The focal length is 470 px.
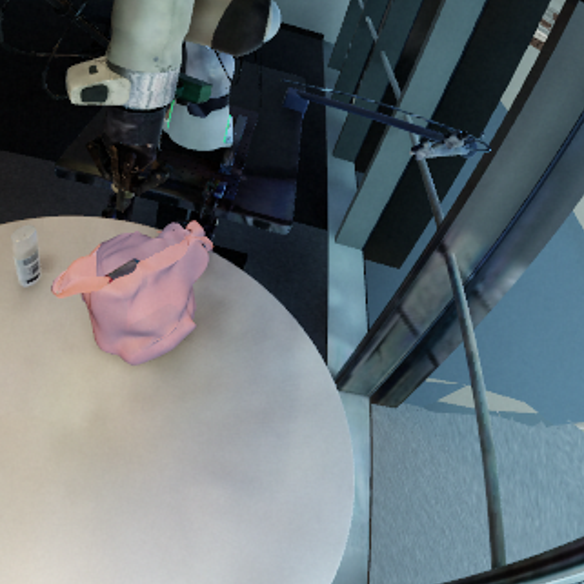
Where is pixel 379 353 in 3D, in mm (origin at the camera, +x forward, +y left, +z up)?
(1842, -352, -248)

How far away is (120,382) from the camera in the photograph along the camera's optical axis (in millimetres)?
687

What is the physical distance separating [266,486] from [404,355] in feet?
4.20

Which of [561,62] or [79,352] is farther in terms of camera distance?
[561,62]

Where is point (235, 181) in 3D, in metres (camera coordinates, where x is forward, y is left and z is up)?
(1.093, 0.134, 0.267)

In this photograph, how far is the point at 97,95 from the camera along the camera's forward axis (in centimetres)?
44.2

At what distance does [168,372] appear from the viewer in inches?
28.66

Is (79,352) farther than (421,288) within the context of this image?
No

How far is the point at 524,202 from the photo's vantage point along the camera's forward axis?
1254 millimetres

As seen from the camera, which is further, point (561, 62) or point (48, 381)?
point (561, 62)

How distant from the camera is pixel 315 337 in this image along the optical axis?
224.1cm

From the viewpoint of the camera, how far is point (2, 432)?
1.853 ft

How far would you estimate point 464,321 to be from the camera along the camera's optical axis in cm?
123.6

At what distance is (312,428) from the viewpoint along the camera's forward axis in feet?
2.45

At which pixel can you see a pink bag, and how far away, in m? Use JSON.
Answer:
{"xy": [161, 301], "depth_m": 0.655}

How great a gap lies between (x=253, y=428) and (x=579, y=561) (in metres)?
0.59

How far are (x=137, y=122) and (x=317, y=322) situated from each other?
73.70 inches

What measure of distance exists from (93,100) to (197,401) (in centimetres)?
47.2
